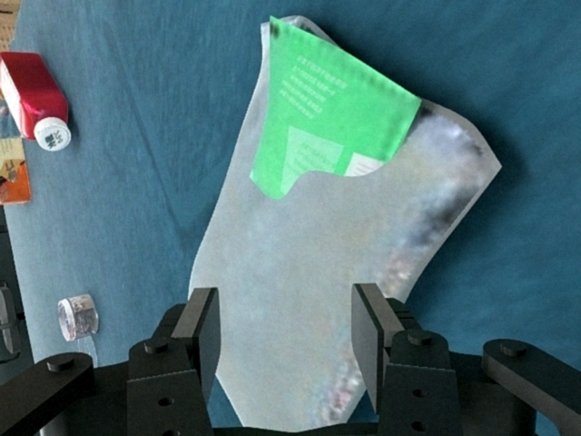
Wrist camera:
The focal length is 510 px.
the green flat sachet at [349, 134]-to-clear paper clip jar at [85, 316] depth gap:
47.0 cm
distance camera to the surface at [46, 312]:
101.3 cm
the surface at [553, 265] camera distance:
19.2 cm
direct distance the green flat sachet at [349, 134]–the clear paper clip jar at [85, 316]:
58.8 cm
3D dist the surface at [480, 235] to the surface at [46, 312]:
99.6 cm
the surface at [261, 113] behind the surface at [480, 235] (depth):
8.3 cm
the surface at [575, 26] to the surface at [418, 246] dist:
9.8 cm
